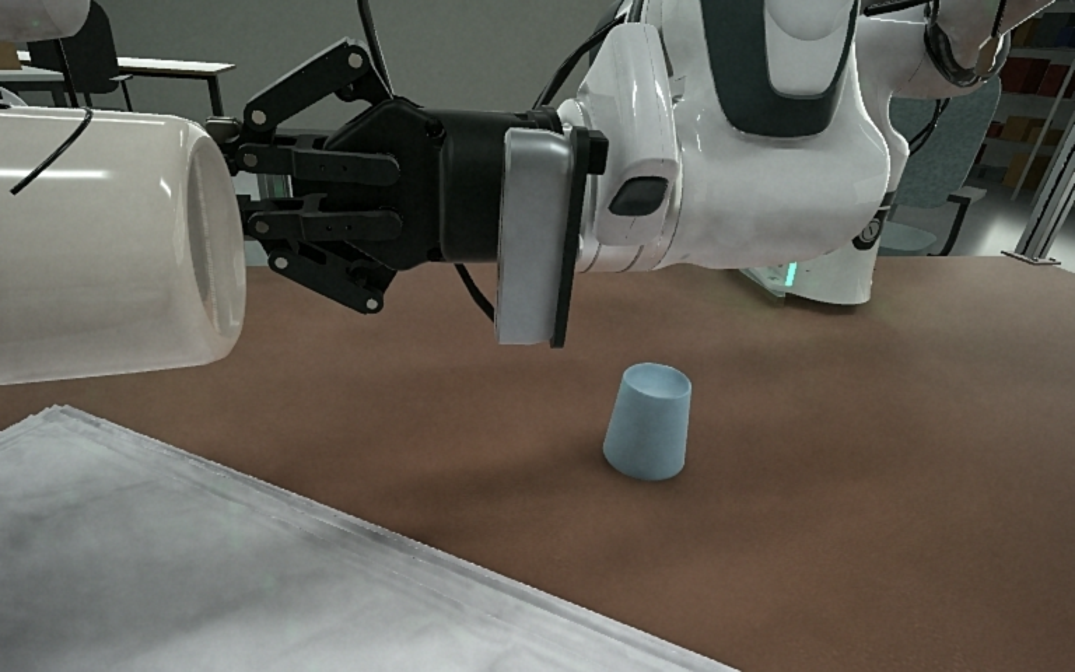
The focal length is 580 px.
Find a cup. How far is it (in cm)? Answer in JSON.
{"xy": [661, 434], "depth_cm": 48.6}
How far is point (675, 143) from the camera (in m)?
0.224
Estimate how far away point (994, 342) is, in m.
0.820
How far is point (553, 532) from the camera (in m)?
0.444
